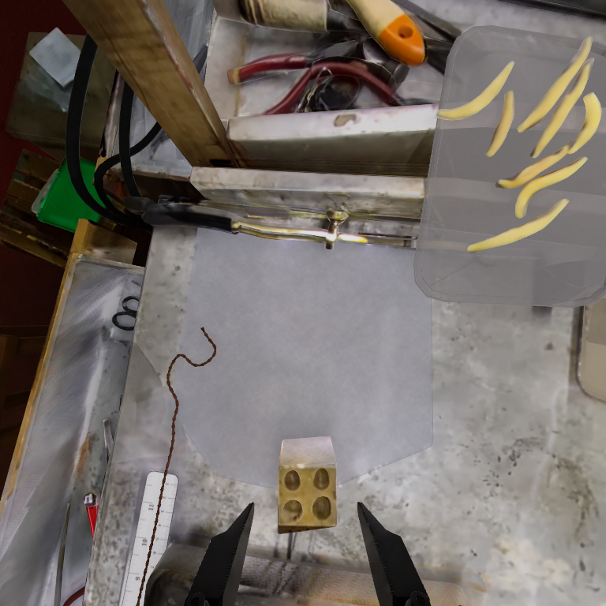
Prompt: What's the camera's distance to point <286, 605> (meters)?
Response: 0.161 m

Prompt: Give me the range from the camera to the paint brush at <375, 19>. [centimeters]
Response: 19.4 cm

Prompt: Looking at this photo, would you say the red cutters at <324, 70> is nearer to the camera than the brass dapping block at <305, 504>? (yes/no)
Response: No

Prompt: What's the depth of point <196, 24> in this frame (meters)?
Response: 0.445 m

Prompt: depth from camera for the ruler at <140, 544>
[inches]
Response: 7.5 in

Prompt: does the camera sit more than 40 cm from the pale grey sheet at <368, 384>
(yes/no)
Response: No

